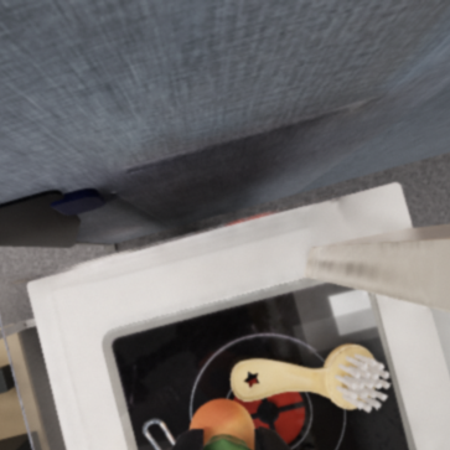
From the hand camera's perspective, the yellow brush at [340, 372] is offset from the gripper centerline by 0.022m up.
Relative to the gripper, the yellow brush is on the right.
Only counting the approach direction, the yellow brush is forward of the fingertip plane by 0.042m.
